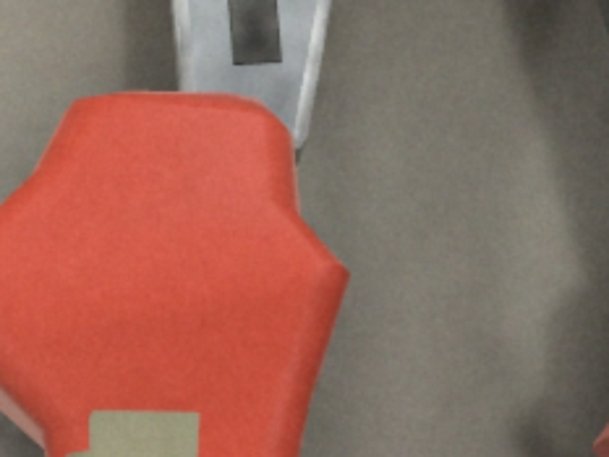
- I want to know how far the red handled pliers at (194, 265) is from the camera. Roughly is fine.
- Looks like 11 centimetres.
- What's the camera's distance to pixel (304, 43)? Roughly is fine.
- I'd estimate 13 centimetres.
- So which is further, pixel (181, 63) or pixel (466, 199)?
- The more distant is pixel (466, 199).
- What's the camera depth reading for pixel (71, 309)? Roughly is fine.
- I'd estimate 11 centimetres.
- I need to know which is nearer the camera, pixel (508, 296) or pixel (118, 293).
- Pretty sure it's pixel (118, 293).
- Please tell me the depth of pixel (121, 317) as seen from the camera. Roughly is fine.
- It's 11 centimetres away.
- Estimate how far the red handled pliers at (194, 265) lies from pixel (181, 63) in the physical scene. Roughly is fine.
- Roughly 2 centimetres.
